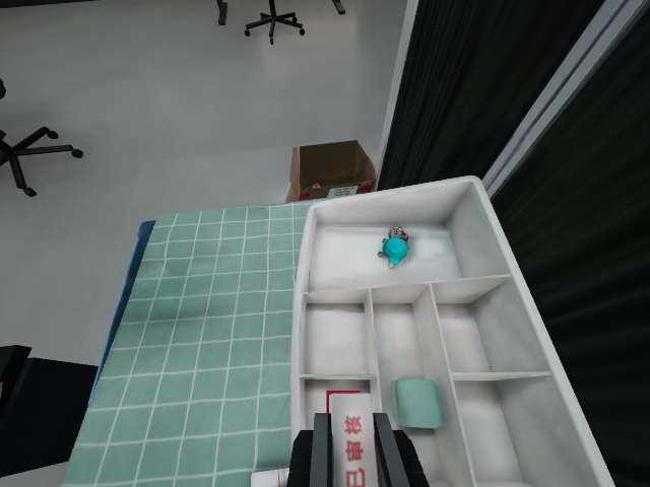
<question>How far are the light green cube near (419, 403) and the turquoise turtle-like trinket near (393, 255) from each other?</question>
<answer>Approximately 116 millimetres</answer>
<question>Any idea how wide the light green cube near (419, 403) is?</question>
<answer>Approximately 30 millimetres</answer>
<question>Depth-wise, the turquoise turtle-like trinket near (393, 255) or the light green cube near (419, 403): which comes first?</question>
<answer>The light green cube</answer>
